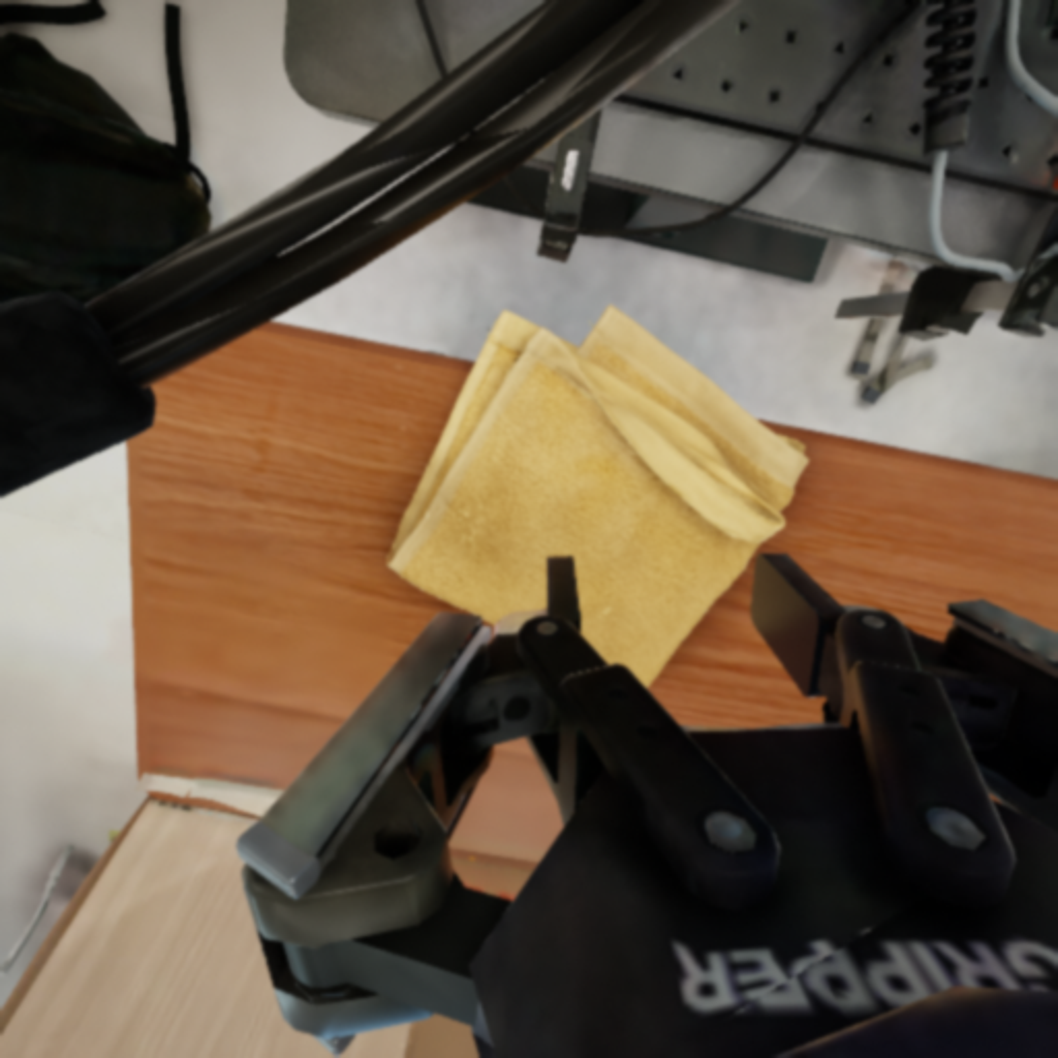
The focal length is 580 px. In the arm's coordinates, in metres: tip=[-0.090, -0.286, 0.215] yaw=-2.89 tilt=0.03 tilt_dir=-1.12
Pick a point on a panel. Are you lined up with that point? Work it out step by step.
Panel: at (79, 897)
Going straight down, the gripper lands at: (606, 463)
Gap right in the picture ≈ -0.338 m
Gap up in the picture ≈ -0.256 m
Picture right, in the arm's axes = (cos(yaw), sin(yaw)) = (cos(-2.89), sin(-2.89)) = (-0.969, -0.249)
Picture up, in the arm's axes = (-sin(yaw), cos(yaw)) = (0.249, -0.969)
Move = gap right × picture right + gap up × picture up = -0.338 × (-0.969, -0.249) + (-0.256) × (0.249, -0.969) = (0.264, 0.332) m
Target = tip + move = (-0.090, -0.286) + (0.264, 0.332) = (0.174, 0.046) m
Distance to move = √(0.264² + 0.332²) = 0.424 m
Lined up (within 0.02 m)? 0.424 ≥ 0.02, so no
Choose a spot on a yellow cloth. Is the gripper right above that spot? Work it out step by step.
Yellow cloth: at (649, 507)
Going straight down, the gripper lands at: (606, 463)
Gap right in the picture ≈ 0.023 m
Gap up in the picture ≈ -0.026 m
Picture right, in the arm's axes = (cos(yaw), sin(yaw)) = (cos(-2.89), sin(-2.89)) = (-0.969, -0.249)
Picture up, in the arm's axes = (-sin(yaw), cos(yaw)) = (0.249, -0.969)
Move = gap right × picture right + gap up × picture up = 0.023 × (-0.969, -0.249) + (-0.026) × (0.249, -0.969) = (-0.029, 0.019) m
Target = tip + move = (-0.090, -0.286) + (-0.029, 0.019) = (-0.119, -0.267) m
Distance to move = √((-0.029)² + 0.019²) = 0.035 m
Lined up (within 0.02 m)? 0.035 ≥ 0.02, so no
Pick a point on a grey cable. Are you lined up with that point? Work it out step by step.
Grey cable: at (941, 164)
Going straight down, the gripper lands at: (606, 463)
Gap right in the picture ≈ 0.161 m
Gap up in the picture ≈ 0.134 m
Picture right, in the arm's axes = (cos(yaw), sin(yaw)) = (cos(-2.89), sin(-2.89)) = (-0.969, -0.249)
Picture up, in the arm's axes = (-sin(yaw), cos(yaw)) = (0.249, -0.969)
Move = gap right × picture right + gap up × picture up = 0.161 × (-0.969, -0.249) + 0.134 × (0.249, -0.969) = (-0.123, -0.170) m
Target = tip + move = (-0.090, -0.286) + (-0.123, -0.170) = (-0.213, -0.456) m
Distance to move = √((-0.123)² + (-0.170)²) = 0.210 m
Lined up (within 0.02 m)? 0.210 ≥ 0.02, so no
